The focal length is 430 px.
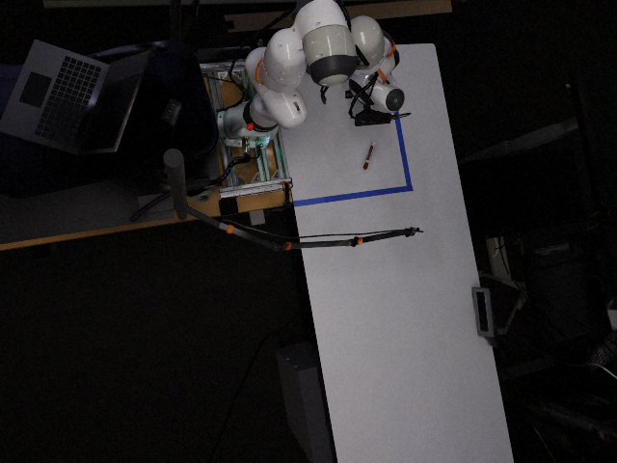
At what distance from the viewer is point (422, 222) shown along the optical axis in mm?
1811

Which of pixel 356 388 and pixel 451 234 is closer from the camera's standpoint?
pixel 356 388

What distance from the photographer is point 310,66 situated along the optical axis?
97.1 cm

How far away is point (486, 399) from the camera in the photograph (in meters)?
1.820

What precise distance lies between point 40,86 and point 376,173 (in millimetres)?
1201

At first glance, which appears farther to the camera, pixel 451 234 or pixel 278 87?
pixel 451 234

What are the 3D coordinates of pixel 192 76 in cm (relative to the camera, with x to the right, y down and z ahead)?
(-37.5, -50.0, 138.9)

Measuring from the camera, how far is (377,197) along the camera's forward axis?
1.767m

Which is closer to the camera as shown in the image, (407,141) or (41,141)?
(41,141)

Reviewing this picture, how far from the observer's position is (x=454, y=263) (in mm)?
1834

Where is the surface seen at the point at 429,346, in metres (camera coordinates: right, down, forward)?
(0.499, 0.475, 1.773)

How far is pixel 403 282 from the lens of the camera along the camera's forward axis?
176.6 cm

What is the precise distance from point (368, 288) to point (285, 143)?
666 millimetres

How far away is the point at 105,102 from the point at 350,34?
75.1 cm

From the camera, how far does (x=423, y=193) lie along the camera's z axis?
1824 mm

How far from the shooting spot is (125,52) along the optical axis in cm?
135.4

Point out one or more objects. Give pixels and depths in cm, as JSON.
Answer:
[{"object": "laptop", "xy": [65, 83], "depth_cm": 129.4}]

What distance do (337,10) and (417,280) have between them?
115.2cm
